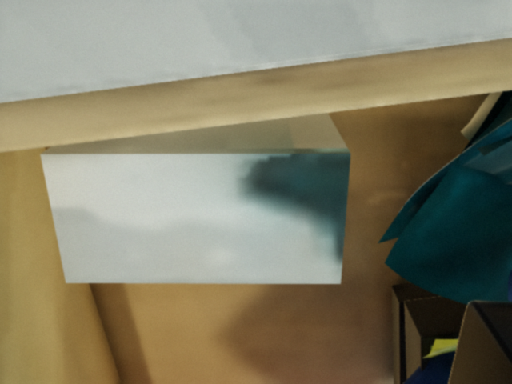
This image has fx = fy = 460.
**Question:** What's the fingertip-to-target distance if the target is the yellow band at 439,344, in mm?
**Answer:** 112

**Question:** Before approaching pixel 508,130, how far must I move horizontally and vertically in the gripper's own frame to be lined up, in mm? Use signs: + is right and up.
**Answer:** [67, 23]

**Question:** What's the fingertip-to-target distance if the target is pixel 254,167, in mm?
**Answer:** 38

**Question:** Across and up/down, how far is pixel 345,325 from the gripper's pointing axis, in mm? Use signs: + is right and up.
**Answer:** [56, -97]

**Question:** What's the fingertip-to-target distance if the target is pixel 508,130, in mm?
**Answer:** 77

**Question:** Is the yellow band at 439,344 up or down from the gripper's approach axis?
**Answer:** down

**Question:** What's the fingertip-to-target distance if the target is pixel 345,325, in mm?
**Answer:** 156

